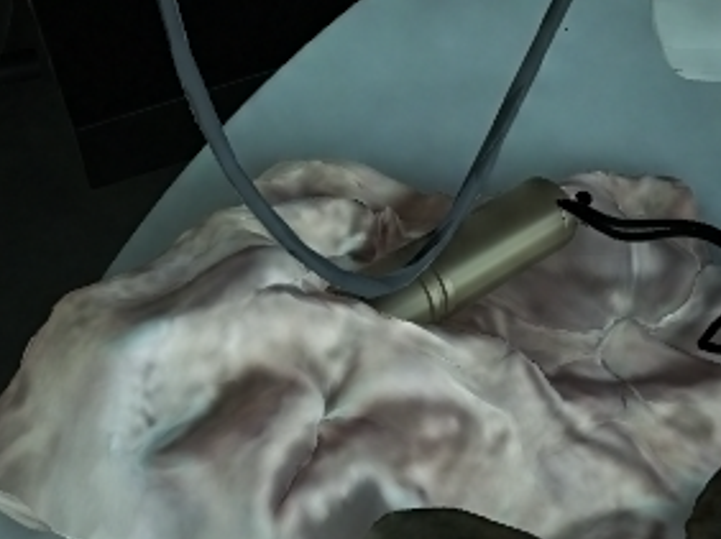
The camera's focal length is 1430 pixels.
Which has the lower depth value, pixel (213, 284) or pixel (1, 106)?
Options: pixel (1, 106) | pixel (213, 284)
pixel (213, 284)
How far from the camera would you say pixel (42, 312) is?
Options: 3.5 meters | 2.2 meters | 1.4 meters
1.4 meters
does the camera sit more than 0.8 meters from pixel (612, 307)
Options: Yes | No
No
